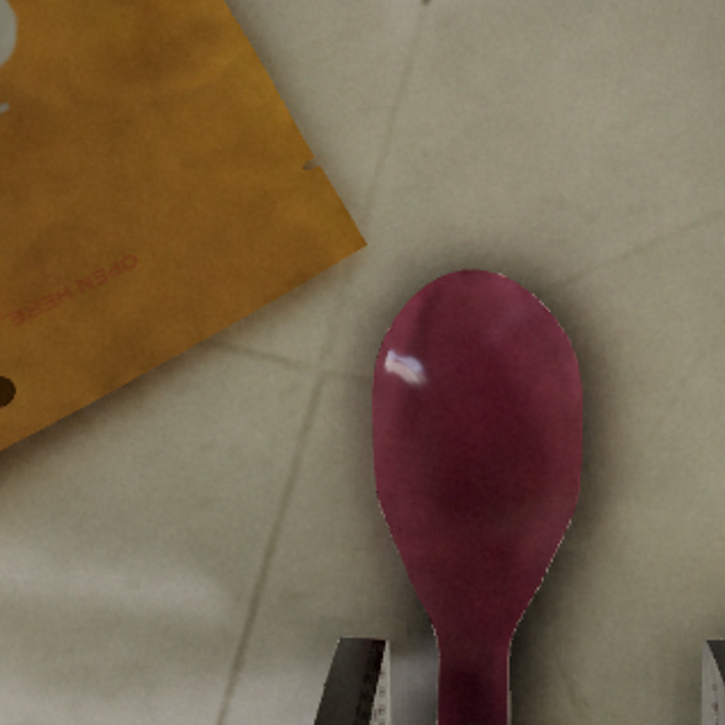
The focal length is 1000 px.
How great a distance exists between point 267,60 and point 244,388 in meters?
0.062

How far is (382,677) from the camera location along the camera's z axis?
0.143 metres

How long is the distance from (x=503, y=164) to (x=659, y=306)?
0.039 meters

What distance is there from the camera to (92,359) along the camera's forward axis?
183 mm

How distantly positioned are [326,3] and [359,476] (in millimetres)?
90

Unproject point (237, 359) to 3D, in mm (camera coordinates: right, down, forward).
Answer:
(-22, -1, 186)

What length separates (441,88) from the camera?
185 mm

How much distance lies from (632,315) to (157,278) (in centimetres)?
8.5

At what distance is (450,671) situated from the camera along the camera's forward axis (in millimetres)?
165

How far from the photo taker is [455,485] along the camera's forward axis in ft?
0.577

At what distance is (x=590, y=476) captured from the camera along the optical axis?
0.574 ft

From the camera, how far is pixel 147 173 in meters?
0.183

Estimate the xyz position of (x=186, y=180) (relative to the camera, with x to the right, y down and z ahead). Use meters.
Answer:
(-0.031, -0.033, 0.184)

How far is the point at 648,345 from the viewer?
0.175 meters
